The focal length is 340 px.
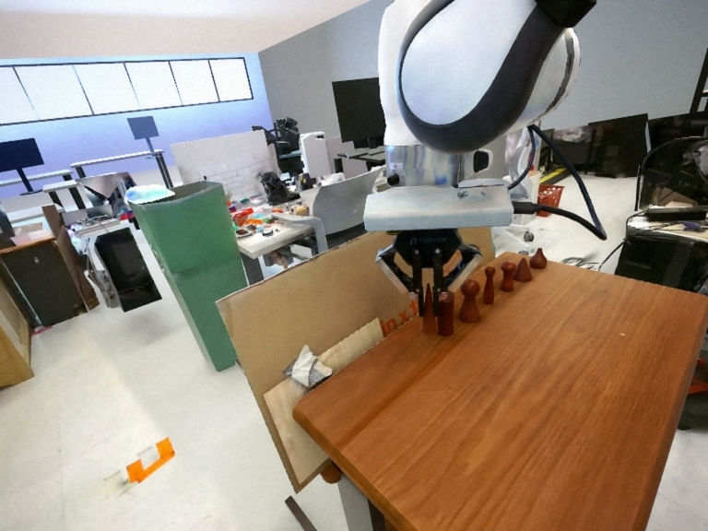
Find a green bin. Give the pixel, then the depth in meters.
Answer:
(196, 274), 1.383 meters

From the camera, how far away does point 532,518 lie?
299 mm

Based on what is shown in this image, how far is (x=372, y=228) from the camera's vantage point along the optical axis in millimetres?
326

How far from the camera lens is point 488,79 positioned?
0.20 m

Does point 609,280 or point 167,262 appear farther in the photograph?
point 167,262

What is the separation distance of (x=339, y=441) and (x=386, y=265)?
0.711ft

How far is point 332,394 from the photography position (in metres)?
0.46

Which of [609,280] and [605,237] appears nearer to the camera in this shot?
[605,237]

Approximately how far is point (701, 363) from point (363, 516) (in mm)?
1349

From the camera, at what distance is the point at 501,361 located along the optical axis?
47.2 cm

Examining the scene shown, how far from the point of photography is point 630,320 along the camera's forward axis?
0.52 metres

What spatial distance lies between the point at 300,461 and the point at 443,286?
319 mm

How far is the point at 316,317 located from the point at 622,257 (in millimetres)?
1466

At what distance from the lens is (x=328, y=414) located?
0.43 m

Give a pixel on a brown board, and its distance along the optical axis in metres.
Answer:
[282, 325], 0.456 metres

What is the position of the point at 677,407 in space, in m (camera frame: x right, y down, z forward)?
(0.366, 0.161, 0.381)

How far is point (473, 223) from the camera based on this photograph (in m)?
0.31

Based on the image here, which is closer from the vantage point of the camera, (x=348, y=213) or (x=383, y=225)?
(x=383, y=225)

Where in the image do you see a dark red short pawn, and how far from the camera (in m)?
(507, 265), 0.607 m

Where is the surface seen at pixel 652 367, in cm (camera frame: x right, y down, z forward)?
(38.3, 13.1, 43.2)

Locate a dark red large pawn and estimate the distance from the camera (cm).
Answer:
[470, 290], 53.4 cm

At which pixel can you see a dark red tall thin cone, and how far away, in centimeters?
[430, 318], 46.0 centimeters
